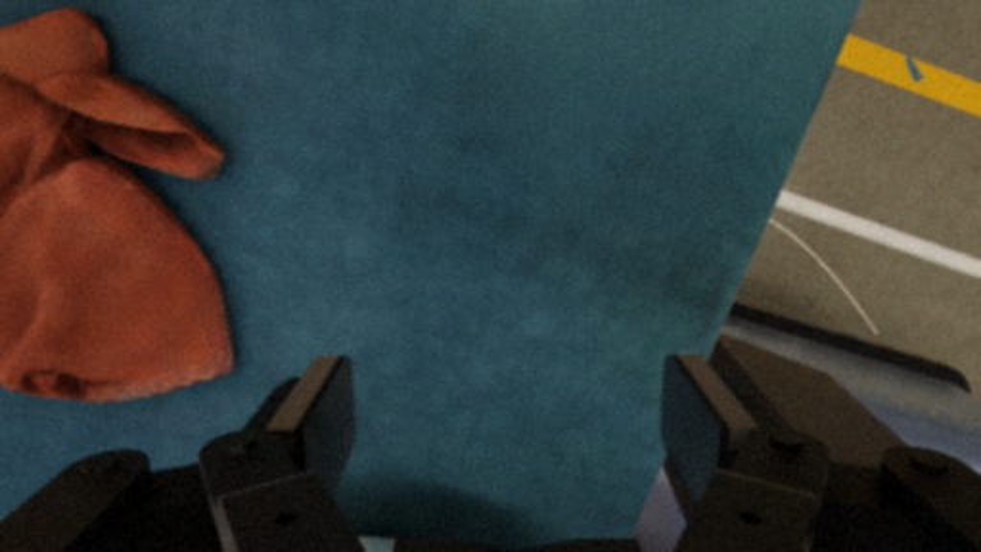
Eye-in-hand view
gripper centering move for the point at [317, 179]	left by 0.088 meters, then up by 0.026 meters
forward gap from the fingertips along the tool axis to the brown cloth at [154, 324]	0.164 meters
fingers to the point at [156, 259] forward along the approach axis	0.165 meters
